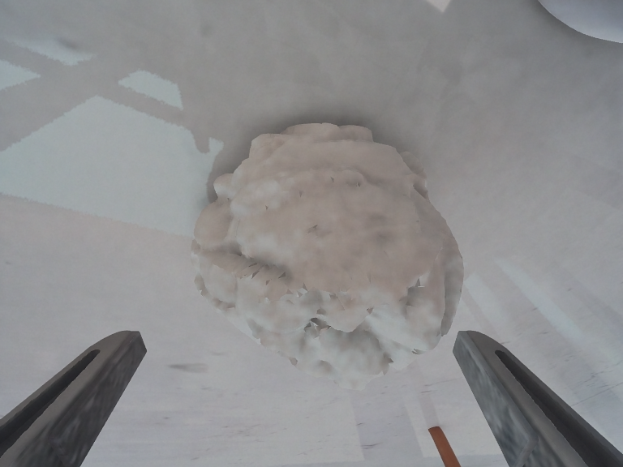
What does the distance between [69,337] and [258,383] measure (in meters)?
0.157

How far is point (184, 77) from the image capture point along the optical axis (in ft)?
0.352

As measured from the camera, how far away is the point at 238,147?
5.00 inches

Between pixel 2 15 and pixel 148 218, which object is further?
pixel 148 218

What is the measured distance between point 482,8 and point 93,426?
177 mm

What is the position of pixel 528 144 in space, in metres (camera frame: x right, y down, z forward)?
(0.112, -0.046, 0.147)

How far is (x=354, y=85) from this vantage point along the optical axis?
0.117 m

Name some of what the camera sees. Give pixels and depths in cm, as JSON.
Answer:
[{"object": "white crumpled trash", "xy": [307, 223], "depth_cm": 7.0}]

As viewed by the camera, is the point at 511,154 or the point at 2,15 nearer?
the point at 2,15

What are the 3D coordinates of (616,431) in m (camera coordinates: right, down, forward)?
(0.767, 0.499, 0.715)

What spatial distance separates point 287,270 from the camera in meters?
0.071

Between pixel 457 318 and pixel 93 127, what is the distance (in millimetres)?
279

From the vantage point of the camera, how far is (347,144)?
0.316 ft

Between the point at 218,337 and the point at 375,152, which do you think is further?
the point at 218,337

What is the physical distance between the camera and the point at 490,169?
15.4 centimetres

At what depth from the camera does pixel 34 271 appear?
154mm

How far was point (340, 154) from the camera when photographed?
92 mm

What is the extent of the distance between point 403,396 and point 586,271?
0.777 ft
